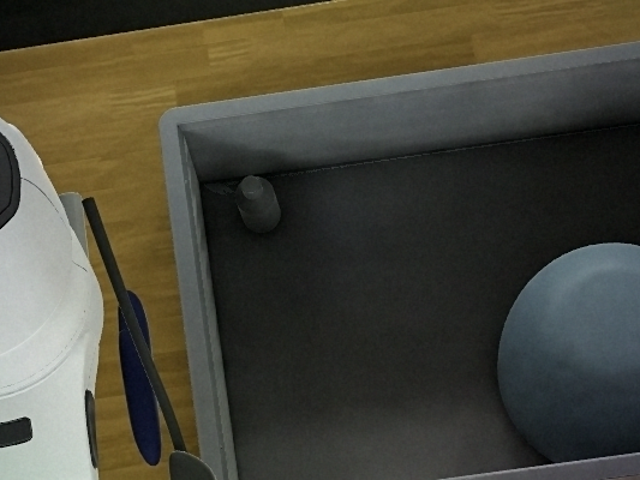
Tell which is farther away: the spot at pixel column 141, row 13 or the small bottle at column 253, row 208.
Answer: spot at pixel column 141, row 13
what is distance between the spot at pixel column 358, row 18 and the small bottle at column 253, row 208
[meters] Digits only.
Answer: 0.20
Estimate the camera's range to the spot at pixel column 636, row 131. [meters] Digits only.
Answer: 1.51
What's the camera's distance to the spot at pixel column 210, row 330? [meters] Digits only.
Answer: 1.38
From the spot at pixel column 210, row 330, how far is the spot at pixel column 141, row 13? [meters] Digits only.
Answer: 1.12
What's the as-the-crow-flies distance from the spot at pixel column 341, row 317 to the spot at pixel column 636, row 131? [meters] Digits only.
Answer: 0.26
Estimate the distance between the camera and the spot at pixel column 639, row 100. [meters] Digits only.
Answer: 1.47
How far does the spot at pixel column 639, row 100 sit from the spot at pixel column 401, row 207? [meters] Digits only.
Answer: 0.19
